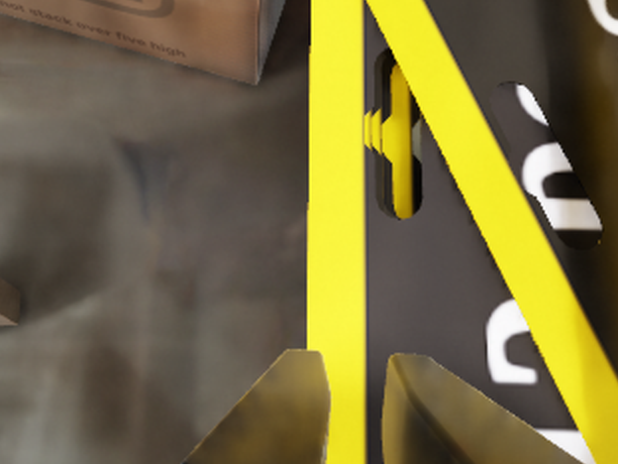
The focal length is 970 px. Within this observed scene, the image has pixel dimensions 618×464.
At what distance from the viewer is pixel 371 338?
13.0cm

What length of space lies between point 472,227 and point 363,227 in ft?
0.05

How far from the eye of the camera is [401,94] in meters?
0.14

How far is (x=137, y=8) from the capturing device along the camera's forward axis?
37.07 inches

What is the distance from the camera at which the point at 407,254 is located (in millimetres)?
133

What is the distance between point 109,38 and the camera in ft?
3.35

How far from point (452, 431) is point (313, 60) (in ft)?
0.24

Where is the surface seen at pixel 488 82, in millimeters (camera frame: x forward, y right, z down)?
(141, 26, -22)

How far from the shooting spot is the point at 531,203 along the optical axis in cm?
13.5

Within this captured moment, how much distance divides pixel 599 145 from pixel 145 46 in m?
0.92

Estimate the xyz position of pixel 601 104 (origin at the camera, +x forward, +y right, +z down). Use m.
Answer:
(0.141, 0.042, -0.018)

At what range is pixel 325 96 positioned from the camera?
0.14 meters

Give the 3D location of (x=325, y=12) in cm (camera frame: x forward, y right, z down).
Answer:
(14.4, 0.3, -3.3)

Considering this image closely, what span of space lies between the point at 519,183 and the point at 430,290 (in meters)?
0.02

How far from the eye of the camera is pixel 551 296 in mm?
131

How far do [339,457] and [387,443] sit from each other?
0.02 metres

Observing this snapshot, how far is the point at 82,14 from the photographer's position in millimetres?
988
